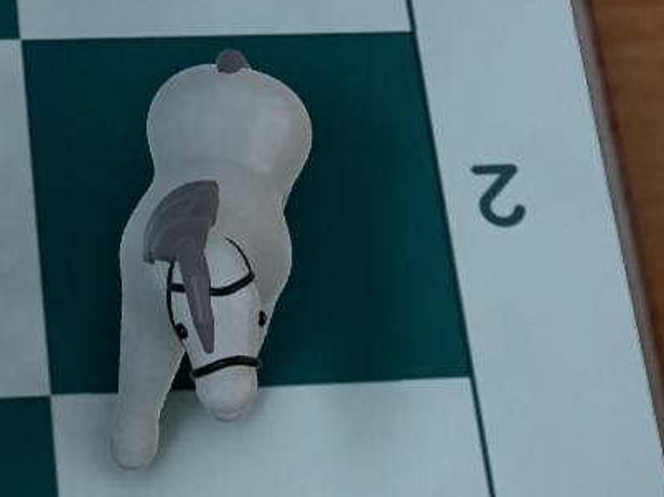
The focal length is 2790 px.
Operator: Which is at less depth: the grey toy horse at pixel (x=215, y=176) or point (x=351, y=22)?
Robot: The grey toy horse at pixel (x=215, y=176).
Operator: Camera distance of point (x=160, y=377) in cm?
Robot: 35.5 centimeters.
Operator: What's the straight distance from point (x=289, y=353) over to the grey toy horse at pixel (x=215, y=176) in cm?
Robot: 4.5 centimeters.
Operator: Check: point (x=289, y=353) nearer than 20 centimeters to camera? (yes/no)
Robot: No.
